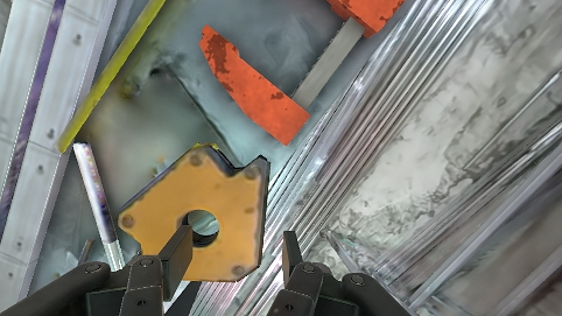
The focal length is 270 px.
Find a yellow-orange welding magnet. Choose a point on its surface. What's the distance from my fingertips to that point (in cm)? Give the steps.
Where the fingertips would meet: at (238, 241), depth ≈ 15.9 cm
Yellow-orange welding magnet: at (236, 206), depth ≈ 19.4 cm
Ahead = object depth − fingertip depth = 19.4 − 15.9 = 3.5 cm
Right of the fingertips ≈ -0.5 cm
Down from the fingertips ≈ -1.5 cm
Total distance = √(ahead² + right² + down²) = √(3.5² + (-0.5)² + (-1.5)²) = 3.8 cm
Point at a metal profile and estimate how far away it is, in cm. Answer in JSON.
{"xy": [63, 78], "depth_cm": 18.5}
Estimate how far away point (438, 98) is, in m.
1.008
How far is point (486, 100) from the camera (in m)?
1.004
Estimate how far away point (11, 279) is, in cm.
21.9
